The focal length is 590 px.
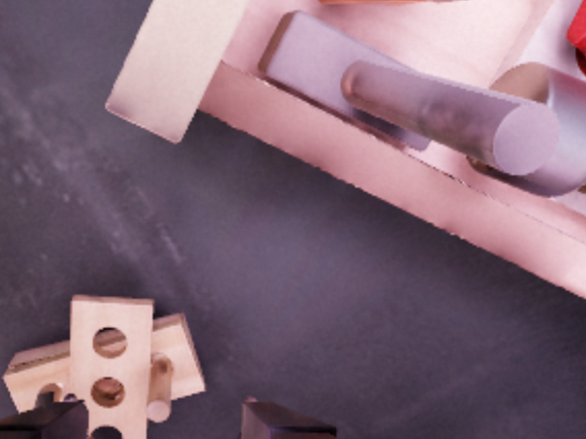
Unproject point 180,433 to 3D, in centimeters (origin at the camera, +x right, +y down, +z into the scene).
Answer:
(-4.8, 8.7, 24.4)

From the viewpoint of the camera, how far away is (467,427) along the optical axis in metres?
0.27

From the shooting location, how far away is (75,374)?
0.20 meters

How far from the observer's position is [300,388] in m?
0.25

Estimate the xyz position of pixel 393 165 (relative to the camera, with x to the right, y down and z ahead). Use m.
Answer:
(0.023, -0.013, 0.148)

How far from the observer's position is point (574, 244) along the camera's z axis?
163 mm

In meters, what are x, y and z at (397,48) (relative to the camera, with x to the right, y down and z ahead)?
(0.033, -0.057, 0.199)

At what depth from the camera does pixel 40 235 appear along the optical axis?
0.683 ft

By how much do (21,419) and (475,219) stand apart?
0.12 m

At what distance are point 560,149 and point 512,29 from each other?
5.5 cm

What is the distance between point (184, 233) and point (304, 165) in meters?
0.05

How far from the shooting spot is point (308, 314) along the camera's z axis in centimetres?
23.8

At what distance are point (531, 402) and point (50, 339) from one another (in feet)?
0.64

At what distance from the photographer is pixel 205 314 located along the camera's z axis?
23.0 centimetres

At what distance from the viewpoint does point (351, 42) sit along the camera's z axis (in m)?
0.17

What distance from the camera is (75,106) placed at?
0.20 metres
